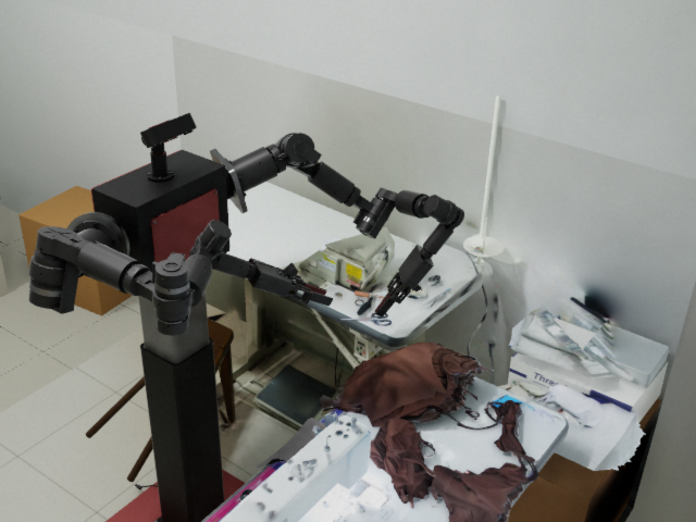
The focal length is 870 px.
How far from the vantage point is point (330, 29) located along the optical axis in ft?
9.848

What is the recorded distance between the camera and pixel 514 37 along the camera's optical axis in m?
2.599

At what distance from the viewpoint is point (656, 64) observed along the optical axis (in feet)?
7.809

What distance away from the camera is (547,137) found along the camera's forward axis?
2.669 meters

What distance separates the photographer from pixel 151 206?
2141 mm

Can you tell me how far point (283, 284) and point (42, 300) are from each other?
0.567 metres

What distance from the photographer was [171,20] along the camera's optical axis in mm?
3456

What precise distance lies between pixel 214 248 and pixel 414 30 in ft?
3.829

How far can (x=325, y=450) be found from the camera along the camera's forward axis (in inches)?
73.66

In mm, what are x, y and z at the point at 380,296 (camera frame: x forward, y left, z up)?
(2785, -103, -113)

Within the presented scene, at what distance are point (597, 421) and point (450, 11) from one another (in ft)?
4.308

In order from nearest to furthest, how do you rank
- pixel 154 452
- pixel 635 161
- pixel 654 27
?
pixel 654 27 < pixel 635 161 < pixel 154 452

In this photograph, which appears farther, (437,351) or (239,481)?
(239,481)

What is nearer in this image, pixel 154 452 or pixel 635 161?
pixel 635 161

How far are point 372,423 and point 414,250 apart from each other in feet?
1.713

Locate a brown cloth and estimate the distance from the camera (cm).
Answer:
(407,365), 228.8 cm

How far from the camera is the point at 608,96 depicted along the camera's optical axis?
2.499 metres

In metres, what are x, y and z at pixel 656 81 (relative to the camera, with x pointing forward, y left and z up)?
(2.398, -0.852, 0.498)
